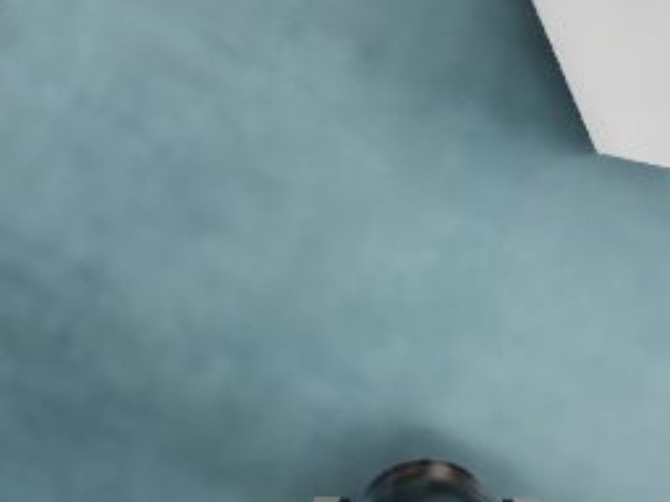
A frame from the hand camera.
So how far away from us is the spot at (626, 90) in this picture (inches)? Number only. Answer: 3.7
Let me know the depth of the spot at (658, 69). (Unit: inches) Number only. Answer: 3.1
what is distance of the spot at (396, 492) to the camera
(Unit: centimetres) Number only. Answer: 11.9
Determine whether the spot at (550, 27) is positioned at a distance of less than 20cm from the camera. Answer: Yes.
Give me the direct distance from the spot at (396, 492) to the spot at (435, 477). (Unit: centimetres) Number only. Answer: 0.8
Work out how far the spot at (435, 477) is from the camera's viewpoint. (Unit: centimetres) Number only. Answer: 12.1
